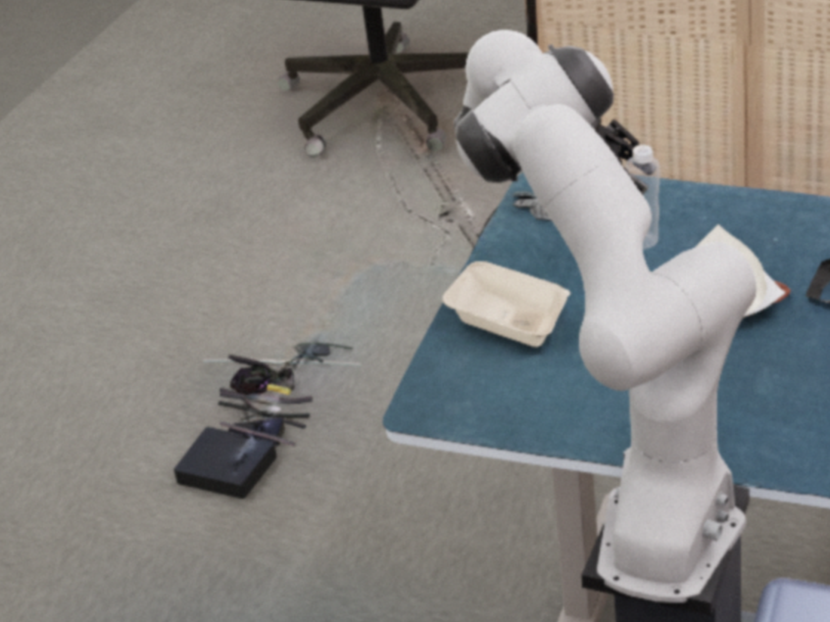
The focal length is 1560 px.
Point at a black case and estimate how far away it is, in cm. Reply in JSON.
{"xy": [226, 462], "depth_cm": 322.9}
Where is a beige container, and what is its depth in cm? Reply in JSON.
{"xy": [478, 308], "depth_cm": 249.8}
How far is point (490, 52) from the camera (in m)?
2.072
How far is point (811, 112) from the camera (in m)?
3.237
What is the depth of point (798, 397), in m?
2.291
